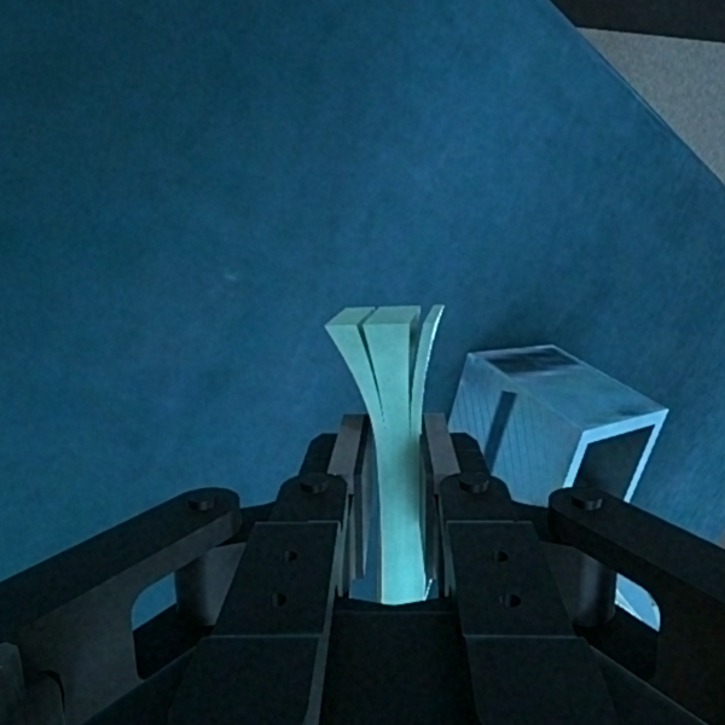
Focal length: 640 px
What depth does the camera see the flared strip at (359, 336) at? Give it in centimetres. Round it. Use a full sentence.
By my estimate, the flared strip at (359, 336) is 14 cm from the camera.

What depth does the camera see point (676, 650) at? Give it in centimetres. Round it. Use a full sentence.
By my estimate, point (676, 650) is 9 cm from the camera.

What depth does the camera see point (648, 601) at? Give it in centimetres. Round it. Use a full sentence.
By my estimate, point (648, 601) is 34 cm from the camera.

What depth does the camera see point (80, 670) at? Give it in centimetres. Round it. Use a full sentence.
By my estimate, point (80, 670) is 9 cm from the camera.

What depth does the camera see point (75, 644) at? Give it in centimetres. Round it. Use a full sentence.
By my estimate, point (75, 644) is 9 cm from the camera.

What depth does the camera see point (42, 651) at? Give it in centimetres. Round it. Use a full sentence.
By my estimate, point (42, 651) is 8 cm from the camera.

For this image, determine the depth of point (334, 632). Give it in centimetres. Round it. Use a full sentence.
The camera sees point (334, 632) at a depth of 8 cm.

